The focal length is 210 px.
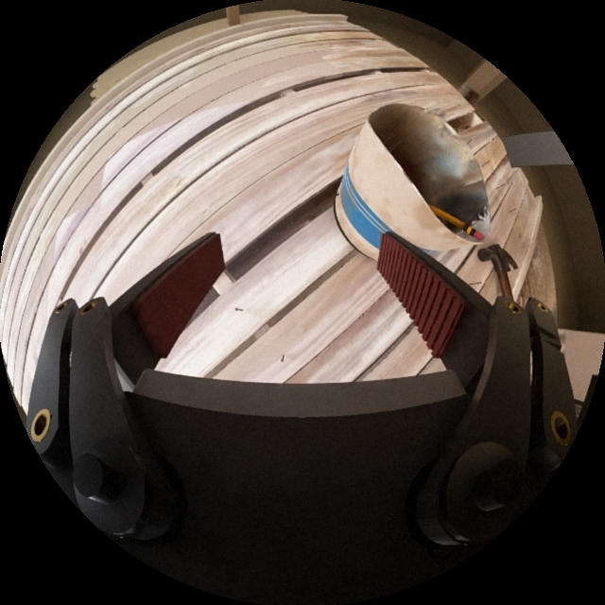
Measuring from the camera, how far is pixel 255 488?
0.015 m

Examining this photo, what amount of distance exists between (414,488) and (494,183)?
2.207ft

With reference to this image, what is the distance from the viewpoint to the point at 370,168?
0.476ft

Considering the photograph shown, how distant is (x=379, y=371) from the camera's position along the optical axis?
11.37 inches

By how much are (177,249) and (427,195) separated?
384 millimetres

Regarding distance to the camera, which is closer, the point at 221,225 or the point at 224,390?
the point at 224,390

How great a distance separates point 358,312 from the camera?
284 mm

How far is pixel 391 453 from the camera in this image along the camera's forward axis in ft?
0.058

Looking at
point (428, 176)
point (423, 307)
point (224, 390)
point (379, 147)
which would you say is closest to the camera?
point (224, 390)

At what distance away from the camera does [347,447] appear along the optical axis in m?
0.019

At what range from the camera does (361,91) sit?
279mm

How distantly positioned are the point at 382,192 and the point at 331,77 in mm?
445

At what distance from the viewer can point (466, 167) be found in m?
0.163

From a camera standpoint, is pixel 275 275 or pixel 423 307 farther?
pixel 275 275

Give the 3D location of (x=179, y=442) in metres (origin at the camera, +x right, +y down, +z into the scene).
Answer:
(-0.015, 0.017, 0.018)

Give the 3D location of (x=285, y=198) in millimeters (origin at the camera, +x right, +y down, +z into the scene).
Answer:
(-23, -147, 270)

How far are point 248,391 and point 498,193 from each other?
672 mm
